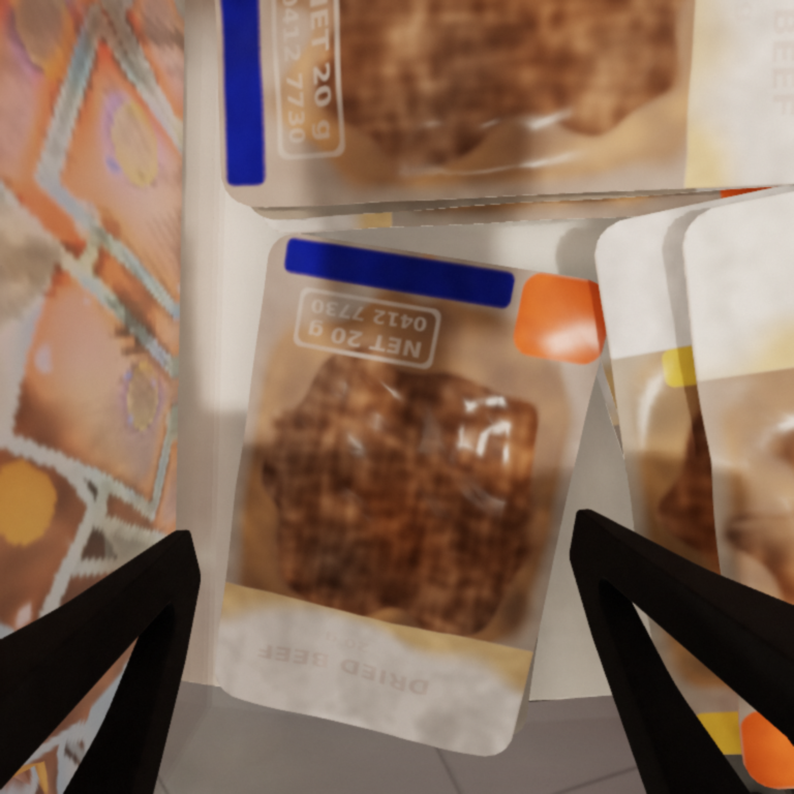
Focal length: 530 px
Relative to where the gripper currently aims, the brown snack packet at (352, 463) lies 8mm left and 10mm up.
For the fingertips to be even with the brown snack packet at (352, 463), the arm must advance 17mm.
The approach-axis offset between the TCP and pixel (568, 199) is 24mm.
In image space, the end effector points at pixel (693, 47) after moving up.
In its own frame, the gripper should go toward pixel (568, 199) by 39mm right and 68mm up.
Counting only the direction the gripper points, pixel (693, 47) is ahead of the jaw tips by 21mm.
